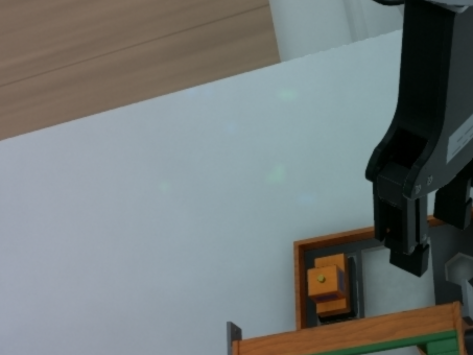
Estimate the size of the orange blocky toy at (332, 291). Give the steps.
True size ≈ 3.7 cm
Opposite edges: (330, 256), (334, 320)
Apparent size = sqrt((334 - 330)^2 + (320 - 256)^2) = 64 px
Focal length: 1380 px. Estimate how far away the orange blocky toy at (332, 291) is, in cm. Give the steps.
Depth = focal length * true size / apparent size = 1380 * 3.7 / 64 = 79.8 cm
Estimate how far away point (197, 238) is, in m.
0.849
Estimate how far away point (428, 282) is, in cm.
78.3
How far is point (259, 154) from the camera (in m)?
0.861
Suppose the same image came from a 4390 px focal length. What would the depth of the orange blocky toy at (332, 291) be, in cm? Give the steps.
Depth = focal length * true size / apparent size = 4390 * 3.7 / 64 = 253.8 cm
